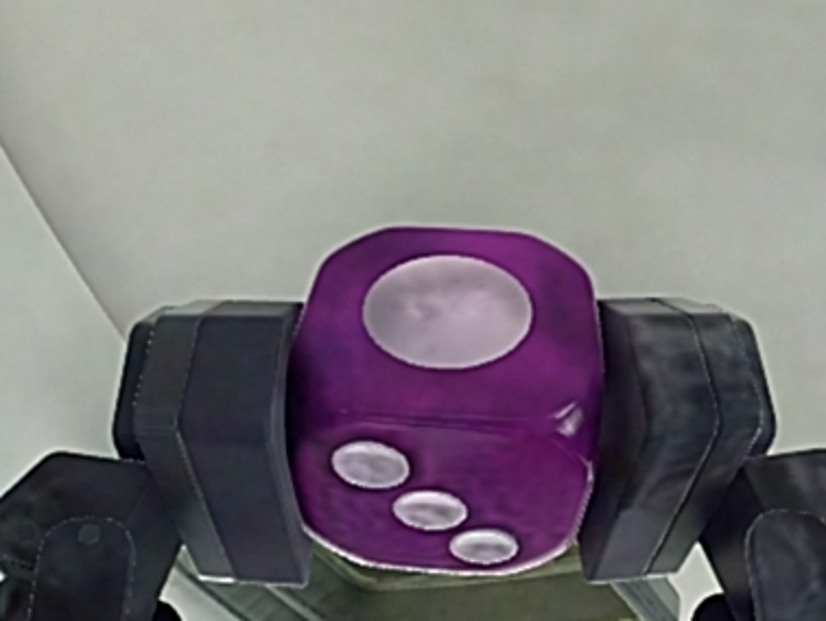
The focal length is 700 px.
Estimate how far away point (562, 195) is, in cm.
16.9
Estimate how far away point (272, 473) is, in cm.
7.2
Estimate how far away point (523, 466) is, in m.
0.074
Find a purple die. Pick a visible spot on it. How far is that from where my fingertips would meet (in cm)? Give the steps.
Where the fingertips would meet: pixel (443, 342), depth ≈ 10.3 cm
Purple die: pixel (422, 475), depth ≈ 7.7 cm
Ahead = object depth - fingertip depth = 7.7 - 10.3 = -2.6 cm
Right of the fingertips ≈ -0.3 cm
Down from the fingertips ≈ 1.2 cm
Straight-line distance = √(ahead² + right² + down²) = √((-2.6)² + (-0.3)² + 1.2²) = 2.9 cm
